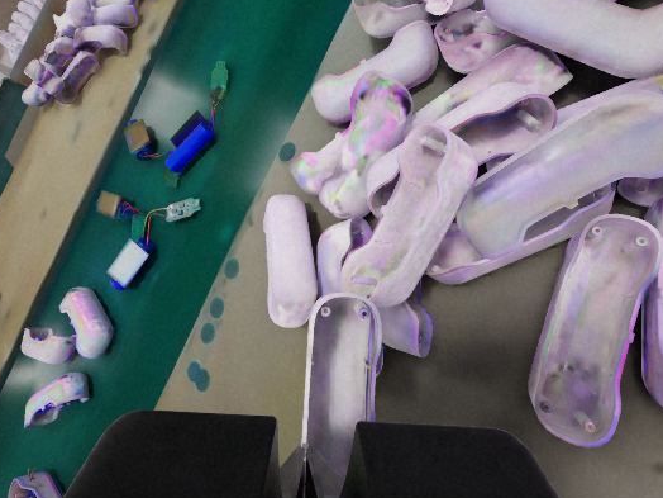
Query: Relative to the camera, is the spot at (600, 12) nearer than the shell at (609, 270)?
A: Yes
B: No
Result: A
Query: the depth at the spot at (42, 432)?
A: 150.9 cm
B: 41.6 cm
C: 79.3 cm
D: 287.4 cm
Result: B
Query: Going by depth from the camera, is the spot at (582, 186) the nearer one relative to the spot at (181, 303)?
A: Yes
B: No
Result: A
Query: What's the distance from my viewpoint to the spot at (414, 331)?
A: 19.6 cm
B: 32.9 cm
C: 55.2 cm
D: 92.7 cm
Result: A
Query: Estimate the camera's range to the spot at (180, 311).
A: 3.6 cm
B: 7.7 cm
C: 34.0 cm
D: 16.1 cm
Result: C
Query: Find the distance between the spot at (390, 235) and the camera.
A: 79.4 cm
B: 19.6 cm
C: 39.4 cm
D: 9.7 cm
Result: B
